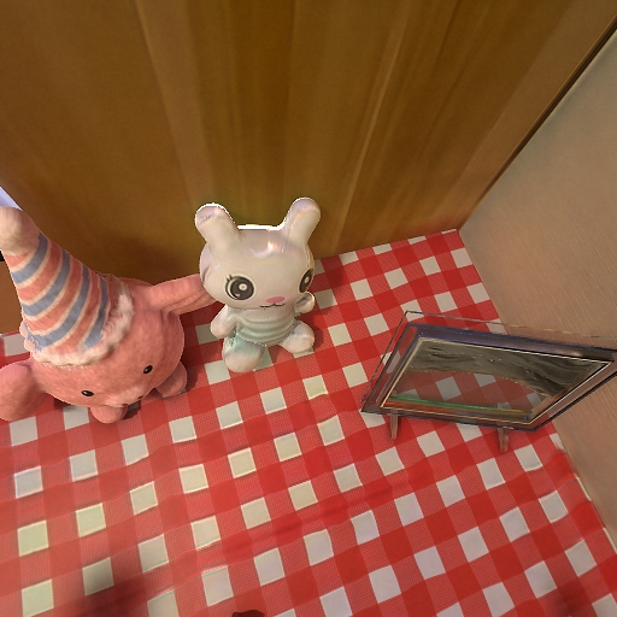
nearer the camera? the pink plush toy at (107, 350) or the white bunny toy at (262, 319)
Return JSON.
Answer:
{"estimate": "pink plush toy"}
nearer the camera? the surface at (184, 376) or the surface at (459, 363)
Return JSON.
Answer:
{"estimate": "surface at (459, 363)"}
nearer the camera? the surface at (500, 351) or the surface at (265, 342)
Return JSON.
Answer:
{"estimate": "surface at (500, 351)"}
What distance is the surface at (218, 293) from the camera at? (in millimeters) Return JSON.
Answer:
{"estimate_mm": 369}
For this image, determine the depth of the surface at (283, 235). (in millimeters) Return JSON.
Answer:
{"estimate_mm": 376}
From the camera's point of view, is the surface at (128, 359) more than 800 millimeters away? Return JSON.
Answer:
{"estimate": false}
